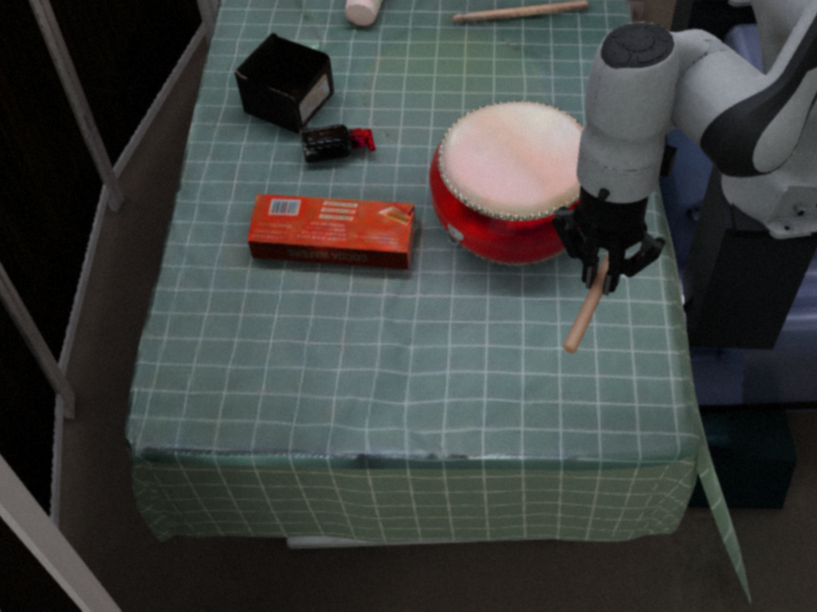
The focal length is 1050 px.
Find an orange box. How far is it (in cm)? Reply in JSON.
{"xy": [277, 215], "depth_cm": 149.0}
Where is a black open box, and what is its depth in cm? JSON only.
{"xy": [287, 73], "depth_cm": 172.6}
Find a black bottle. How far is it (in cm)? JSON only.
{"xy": [320, 151], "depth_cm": 158.0}
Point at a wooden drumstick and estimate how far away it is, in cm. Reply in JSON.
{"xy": [583, 323], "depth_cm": 120.5}
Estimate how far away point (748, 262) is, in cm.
158.8
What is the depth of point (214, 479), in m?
1.343
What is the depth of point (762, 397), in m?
1.939
